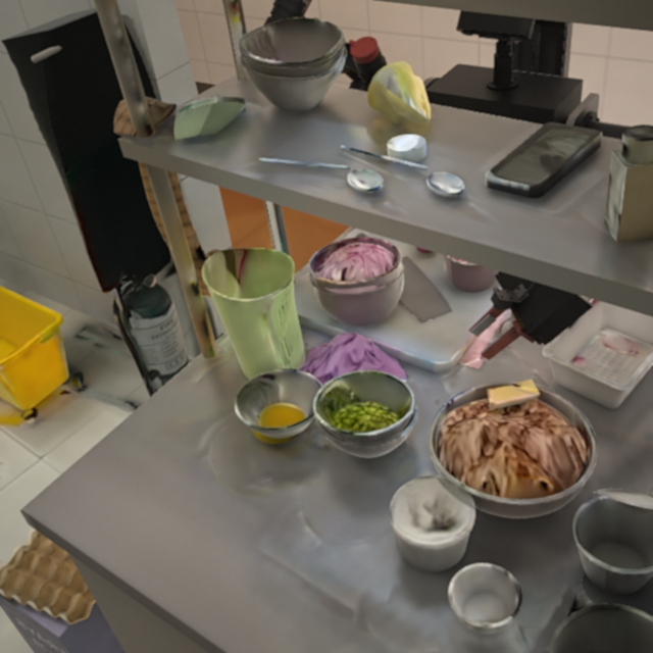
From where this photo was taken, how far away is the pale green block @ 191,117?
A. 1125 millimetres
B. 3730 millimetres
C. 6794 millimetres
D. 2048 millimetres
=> A
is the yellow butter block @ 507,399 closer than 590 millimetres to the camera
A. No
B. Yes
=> A
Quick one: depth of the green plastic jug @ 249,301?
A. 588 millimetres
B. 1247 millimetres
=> B
